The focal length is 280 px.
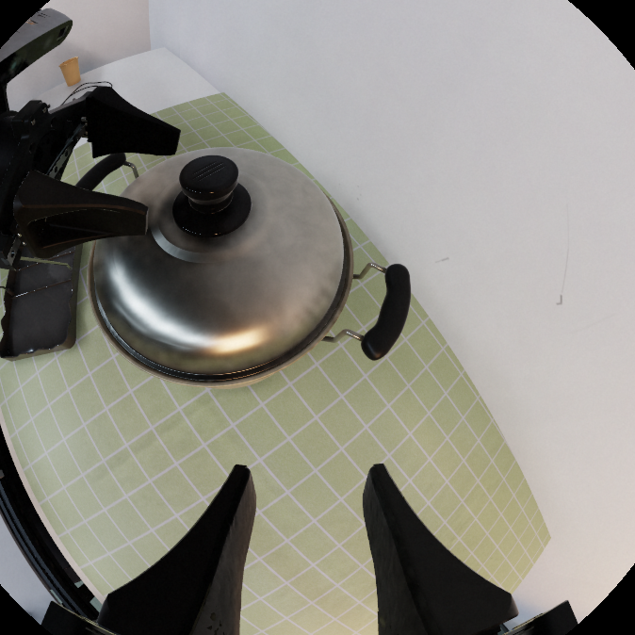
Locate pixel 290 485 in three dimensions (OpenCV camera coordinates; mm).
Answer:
(-28, 182, 267)

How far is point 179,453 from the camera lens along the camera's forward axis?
0.824 feet

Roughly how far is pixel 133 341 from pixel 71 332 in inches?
7.84

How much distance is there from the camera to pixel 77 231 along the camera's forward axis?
0.111 metres

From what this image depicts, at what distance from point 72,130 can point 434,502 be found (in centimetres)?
51.8

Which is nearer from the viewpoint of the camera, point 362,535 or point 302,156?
point 362,535

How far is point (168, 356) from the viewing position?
155 mm

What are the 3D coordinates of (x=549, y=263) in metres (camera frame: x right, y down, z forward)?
(0.221, -0.051, 0.201)

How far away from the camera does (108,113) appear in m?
0.109

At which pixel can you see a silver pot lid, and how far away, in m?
[184,291], 0.151 m

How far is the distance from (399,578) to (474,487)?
0.377m

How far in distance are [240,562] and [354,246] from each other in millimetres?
386

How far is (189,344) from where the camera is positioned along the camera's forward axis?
0.497ft

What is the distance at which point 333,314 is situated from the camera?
21.1 centimetres

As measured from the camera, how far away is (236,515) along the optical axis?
0.068 meters

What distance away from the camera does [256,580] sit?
0.214 m

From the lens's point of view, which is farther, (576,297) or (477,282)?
(477,282)

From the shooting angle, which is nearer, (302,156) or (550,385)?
(550,385)
